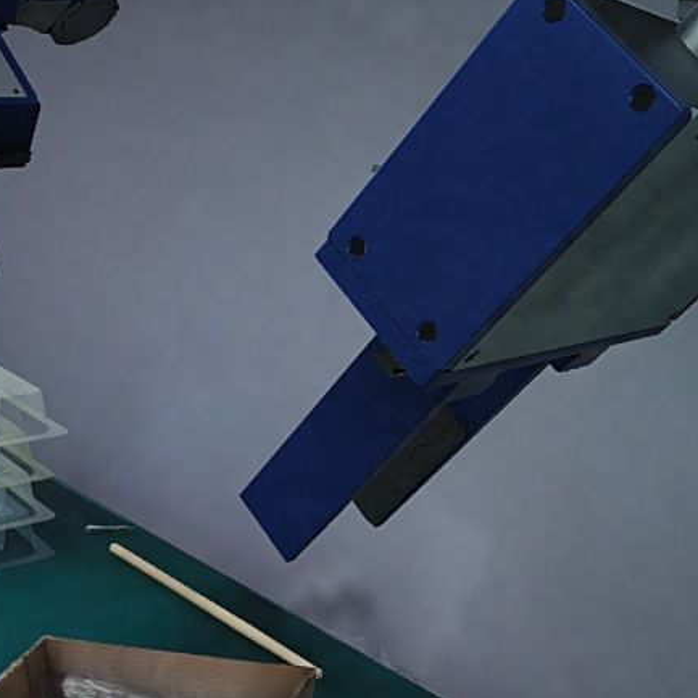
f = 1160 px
distance from camera to the light wooden stick at 115,547 = 654 mm.
pixel 618,382 depth estimate = 1314 mm.
distance between pixel 687,455 and the light wooden stick at 115,547 = 782 mm.
depth order pixel 445,205 vs pixel 439,453 - farther = Pixel 439,453.
spatial distance pixel 445,205 to pixel 618,382 = 1098 mm.
pixel 153,398-pixel 627,643 closer to camera = Pixel 627,643.
